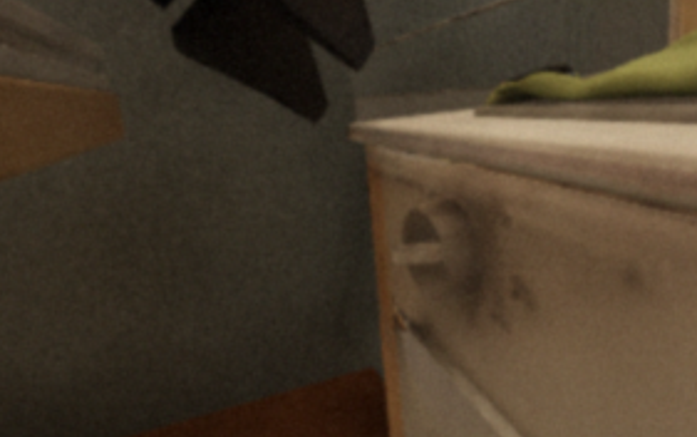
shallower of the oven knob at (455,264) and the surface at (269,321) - the oven knob at (455,264)
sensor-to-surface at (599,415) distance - 11 centimeters
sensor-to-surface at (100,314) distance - 31 centimeters
